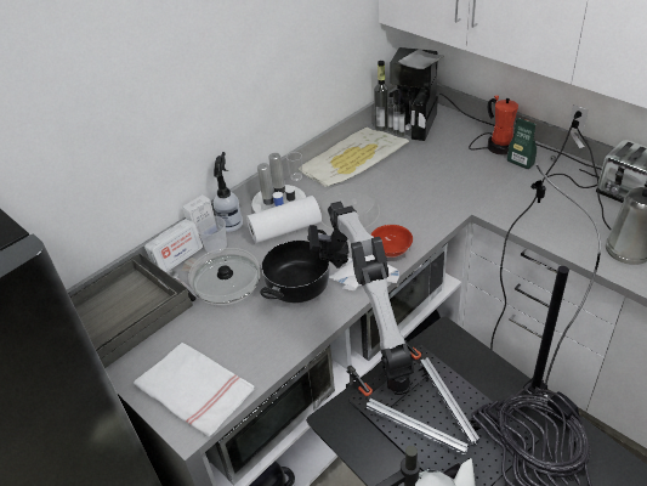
Compute the depth of the black pot at <285, 282> in camera coordinates. (Unit: feet) Answer: 7.9 feet
Compute the depth of the patterned beige cloth at <381, 146> in camera coordinates. (Unit: feet) Answer: 9.9 feet
Compute the depth of the coffee maker at <426, 118> in camera coordinates. (Unit: feet) Answer: 9.9 feet
Compute the depth of the folded white towel at <193, 389> in camera coordinates. (Unit: feet) Answer: 6.8 feet
Compute the depth of the wooden tray at <128, 301> in camera coordinates. (Unit: feet) Answer: 7.7 feet
Compute the depth of pixel <367, 446> in camera coordinates. (Unit: feet) Answer: 5.9 feet
